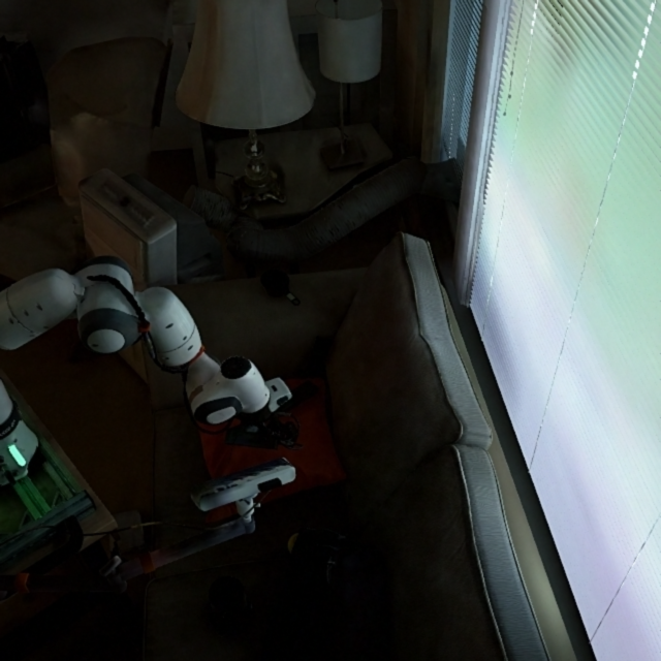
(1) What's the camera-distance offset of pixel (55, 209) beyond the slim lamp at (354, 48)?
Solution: 0.42 m.
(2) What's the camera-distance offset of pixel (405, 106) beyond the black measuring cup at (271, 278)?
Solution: 0.87 m.
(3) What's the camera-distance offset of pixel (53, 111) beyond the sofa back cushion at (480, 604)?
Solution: 1.68 m.
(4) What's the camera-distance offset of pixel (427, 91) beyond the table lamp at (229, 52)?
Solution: 0.48 m.
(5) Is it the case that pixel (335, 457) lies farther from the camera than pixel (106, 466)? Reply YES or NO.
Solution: NO.
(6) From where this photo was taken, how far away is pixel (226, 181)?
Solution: 3.04 m.
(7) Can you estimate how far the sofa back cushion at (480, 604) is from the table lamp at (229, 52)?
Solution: 1.74 m.
